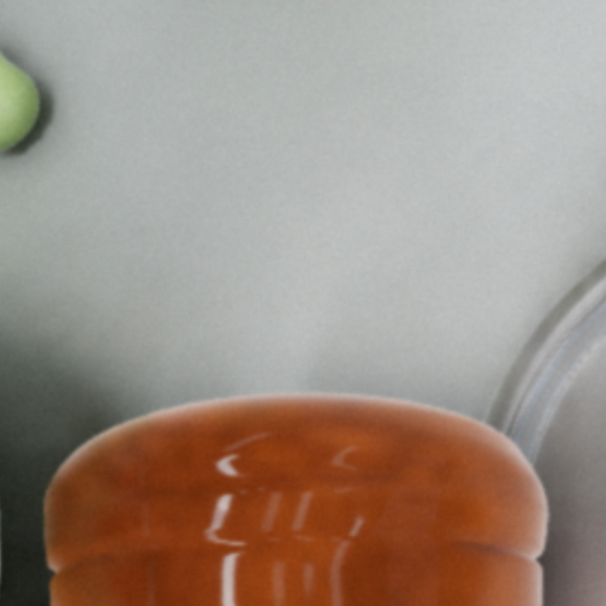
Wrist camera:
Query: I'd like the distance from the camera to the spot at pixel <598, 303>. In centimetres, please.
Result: 10.7
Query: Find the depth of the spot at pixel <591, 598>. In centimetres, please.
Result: 10.1
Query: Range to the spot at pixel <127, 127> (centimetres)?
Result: 13.2
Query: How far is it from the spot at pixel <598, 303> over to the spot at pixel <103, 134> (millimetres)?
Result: 49
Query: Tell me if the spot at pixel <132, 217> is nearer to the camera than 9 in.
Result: yes
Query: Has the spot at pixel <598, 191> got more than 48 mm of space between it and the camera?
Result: yes
